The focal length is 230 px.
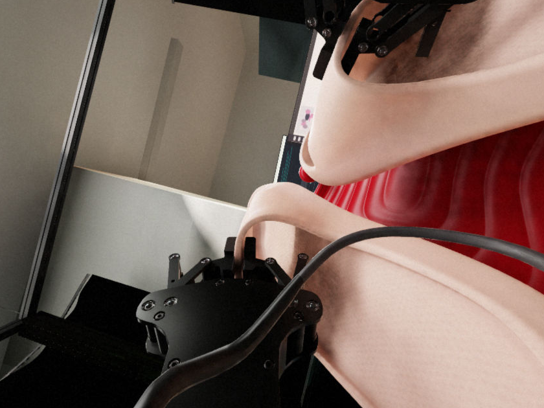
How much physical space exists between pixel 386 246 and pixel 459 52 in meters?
0.113

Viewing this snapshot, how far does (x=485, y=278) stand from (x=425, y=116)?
0.259 feet

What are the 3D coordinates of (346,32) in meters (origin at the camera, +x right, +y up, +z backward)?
(0.042, 0.098, -0.126)

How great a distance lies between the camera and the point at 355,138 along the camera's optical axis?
145 millimetres

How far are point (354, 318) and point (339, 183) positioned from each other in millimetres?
107

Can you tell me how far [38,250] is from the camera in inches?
40.16

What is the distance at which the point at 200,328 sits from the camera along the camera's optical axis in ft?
0.329

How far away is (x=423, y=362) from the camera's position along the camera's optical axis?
0.101 metres

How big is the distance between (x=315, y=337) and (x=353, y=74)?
20.3 centimetres

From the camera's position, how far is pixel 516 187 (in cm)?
15.9

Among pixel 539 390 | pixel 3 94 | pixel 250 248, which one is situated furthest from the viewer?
pixel 3 94

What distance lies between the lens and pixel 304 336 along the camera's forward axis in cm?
12.0

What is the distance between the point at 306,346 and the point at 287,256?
107 millimetres

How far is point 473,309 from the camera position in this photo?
3.48 inches

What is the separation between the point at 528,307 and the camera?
80 mm

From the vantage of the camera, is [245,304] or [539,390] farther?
[245,304]

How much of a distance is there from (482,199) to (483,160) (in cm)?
3.0

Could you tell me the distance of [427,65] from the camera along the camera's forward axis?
14.4cm

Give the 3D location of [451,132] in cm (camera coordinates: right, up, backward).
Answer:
(9.2, 3.7, -12.0)

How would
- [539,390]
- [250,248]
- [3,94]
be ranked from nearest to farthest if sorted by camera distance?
1. [539,390]
2. [250,248]
3. [3,94]

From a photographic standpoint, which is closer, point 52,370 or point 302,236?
point 302,236

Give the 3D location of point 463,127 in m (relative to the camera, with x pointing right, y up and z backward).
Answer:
(0.094, 0.038, -0.115)

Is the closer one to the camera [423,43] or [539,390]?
[539,390]
